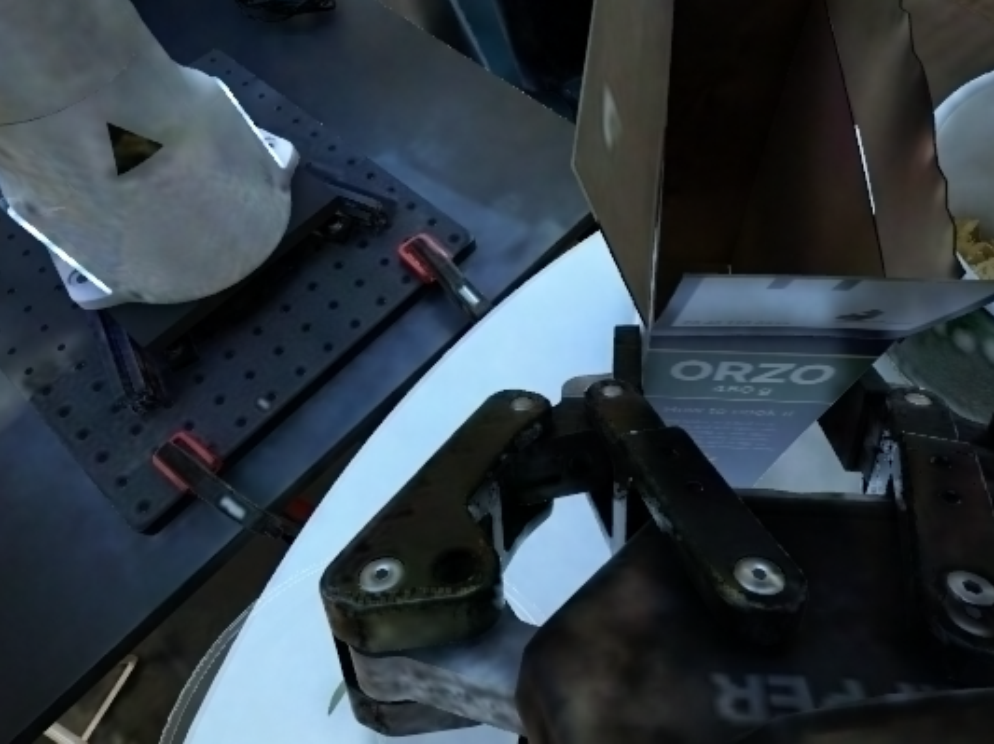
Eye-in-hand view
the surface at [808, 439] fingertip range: 8.3 centimeters
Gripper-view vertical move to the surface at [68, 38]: up
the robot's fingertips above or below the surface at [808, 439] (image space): above
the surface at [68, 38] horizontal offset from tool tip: left 29.4 centimeters
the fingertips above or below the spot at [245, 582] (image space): above
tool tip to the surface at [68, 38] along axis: 15.8 centimeters
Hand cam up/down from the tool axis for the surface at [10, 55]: up
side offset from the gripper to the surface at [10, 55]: left 30.9 centimeters
